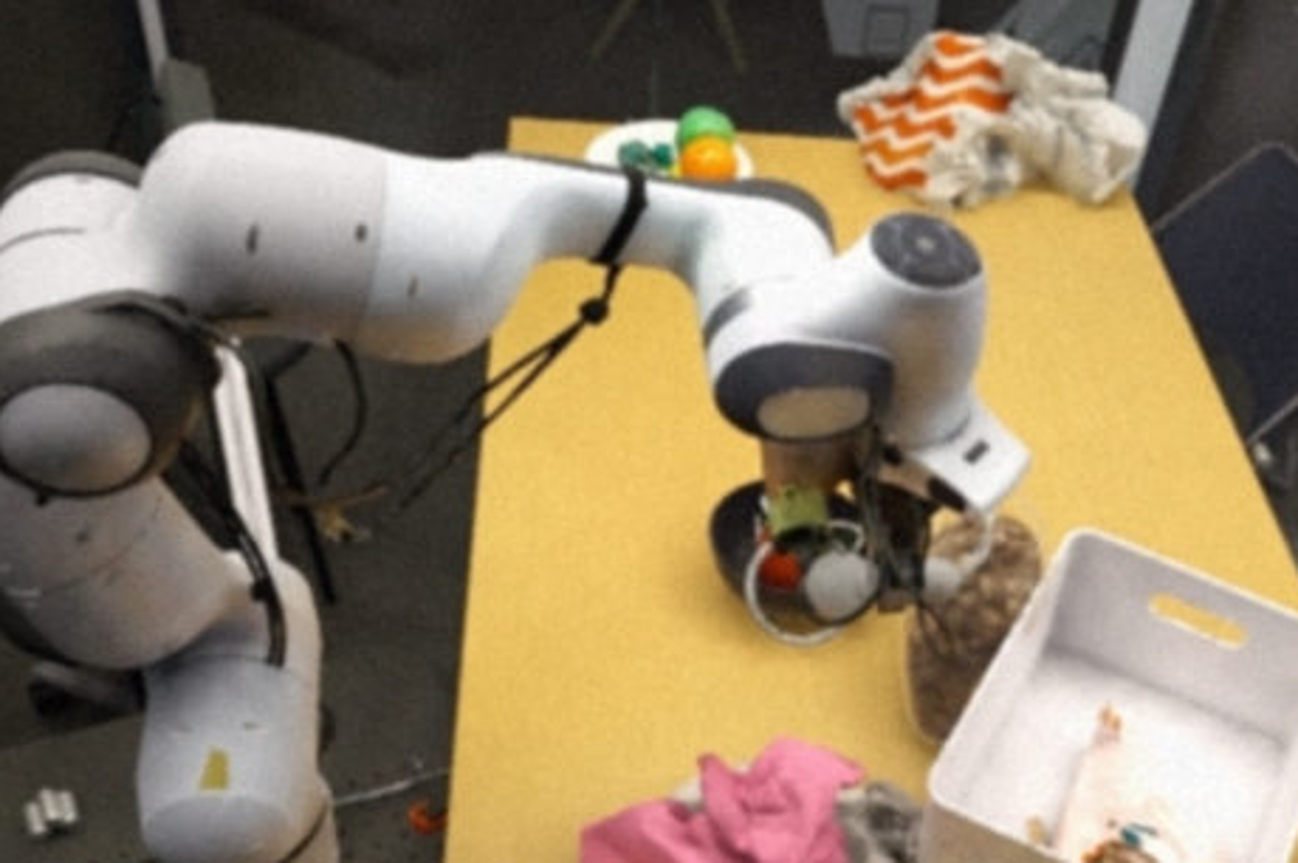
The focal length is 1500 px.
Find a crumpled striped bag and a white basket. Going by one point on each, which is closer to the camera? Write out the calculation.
Crumpled striped bag: at (1036, 119), depth ≈ 210.6 cm
White basket: at (1237, 751), depth ≈ 149.0 cm
Depths: 149.0 < 210.6
Answer: white basket
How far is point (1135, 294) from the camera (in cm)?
204.8
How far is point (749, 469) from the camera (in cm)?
169.1
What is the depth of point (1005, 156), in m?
2.151
